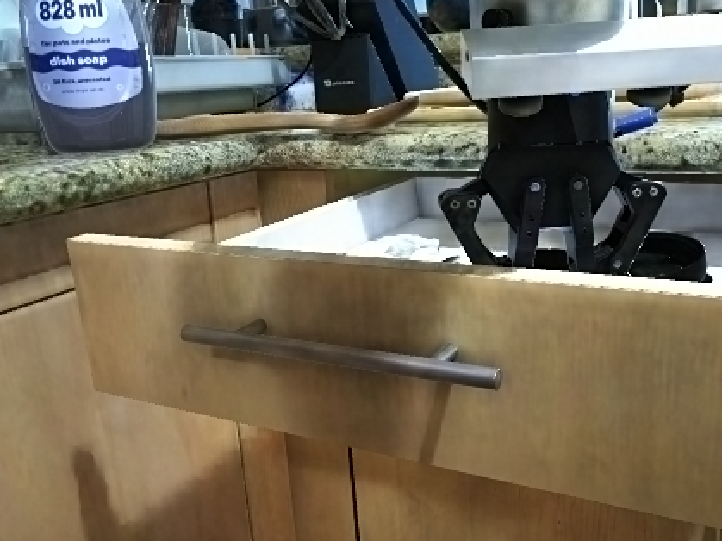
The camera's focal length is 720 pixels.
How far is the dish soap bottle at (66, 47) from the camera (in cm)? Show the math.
Physical span ≈ 11.4 cm
Edges: (22, 52), (149, 39)
Span in pixels = √((149 − 22)² + (52 − 39)²) = 128 px
Depth = focal length × physical span ÷ span in pixels = 720 × 11.4 ÷ 128 = 64.1 cm
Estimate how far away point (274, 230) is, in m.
0.646
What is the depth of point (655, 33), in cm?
32.9
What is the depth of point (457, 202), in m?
0.418
